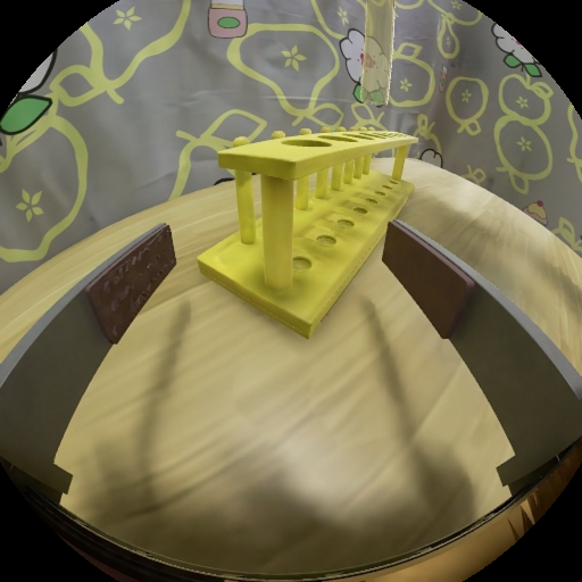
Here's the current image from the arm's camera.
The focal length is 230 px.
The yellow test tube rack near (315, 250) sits 5.5 inches from the camera.
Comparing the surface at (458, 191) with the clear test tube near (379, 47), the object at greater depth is the surface at (458, 191).
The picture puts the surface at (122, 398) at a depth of 3.2 inches.
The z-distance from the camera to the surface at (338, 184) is 8.4 inches.
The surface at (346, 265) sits 5.1 inches from the camera.
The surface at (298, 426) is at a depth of 3.2 inches.
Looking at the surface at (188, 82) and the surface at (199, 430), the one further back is the surface at (188, 82).
